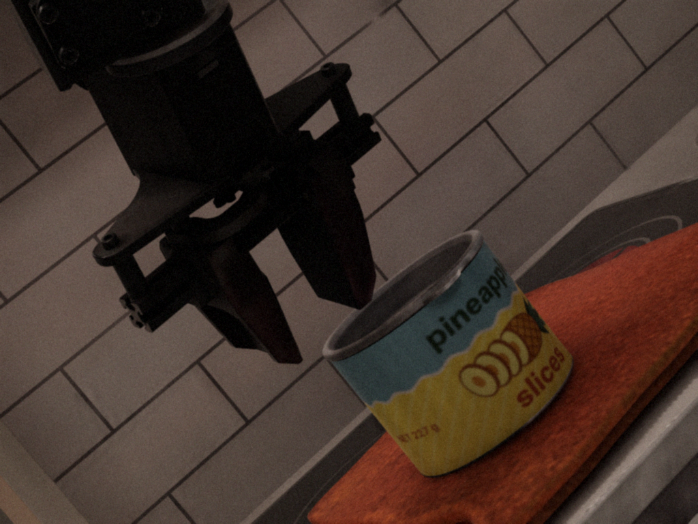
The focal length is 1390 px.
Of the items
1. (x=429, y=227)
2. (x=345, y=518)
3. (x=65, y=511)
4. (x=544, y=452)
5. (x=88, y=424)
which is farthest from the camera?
(x=429, y=227)

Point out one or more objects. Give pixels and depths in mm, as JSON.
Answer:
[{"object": "pineapple can", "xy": [414, 291], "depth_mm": 485}]

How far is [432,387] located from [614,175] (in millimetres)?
346

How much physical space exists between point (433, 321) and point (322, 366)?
247mm

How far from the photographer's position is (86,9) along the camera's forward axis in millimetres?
352

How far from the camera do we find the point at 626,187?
712mm

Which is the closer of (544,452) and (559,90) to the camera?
(544,452)

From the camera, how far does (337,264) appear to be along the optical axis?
427 mm

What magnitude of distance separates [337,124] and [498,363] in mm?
90

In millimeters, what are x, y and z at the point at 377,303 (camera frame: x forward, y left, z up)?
(484, -10, -15)

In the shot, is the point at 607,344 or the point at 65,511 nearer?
the point at 607,344

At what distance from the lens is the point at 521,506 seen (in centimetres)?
39.3

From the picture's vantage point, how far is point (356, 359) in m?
0.44

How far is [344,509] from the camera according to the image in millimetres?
488

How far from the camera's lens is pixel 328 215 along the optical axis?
41.9 cm

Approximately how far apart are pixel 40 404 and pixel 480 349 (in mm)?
261

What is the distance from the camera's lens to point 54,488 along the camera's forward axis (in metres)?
0.54

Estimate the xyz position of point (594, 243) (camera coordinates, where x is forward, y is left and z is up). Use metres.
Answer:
(0.622, -0.110, 0.008)
